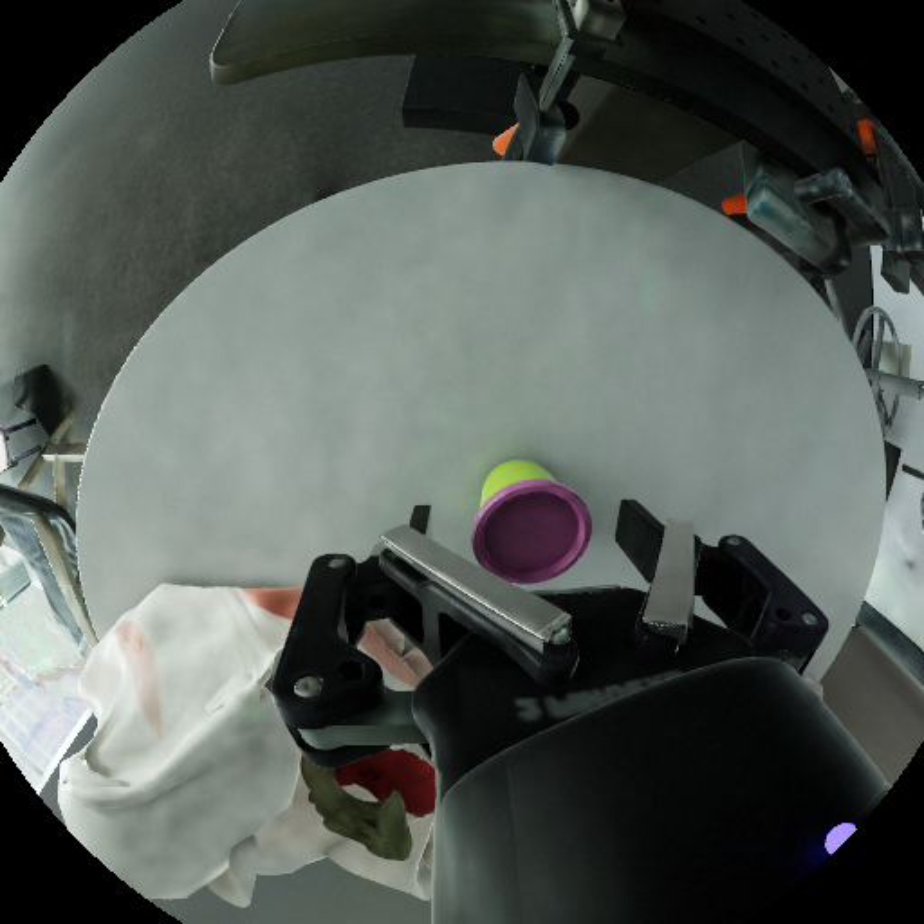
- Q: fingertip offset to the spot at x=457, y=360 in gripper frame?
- Left by 1.2 inches / up by 2.7 inches / forward by 1.1 inches
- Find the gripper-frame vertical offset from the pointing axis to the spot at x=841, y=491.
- Down by 0.7 inches
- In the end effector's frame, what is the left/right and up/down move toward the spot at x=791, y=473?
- Right by 8.7 inches / up by 0.1 inches
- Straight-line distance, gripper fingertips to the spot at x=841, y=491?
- 12.7 inches
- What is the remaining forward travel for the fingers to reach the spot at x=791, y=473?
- 1.2 inches
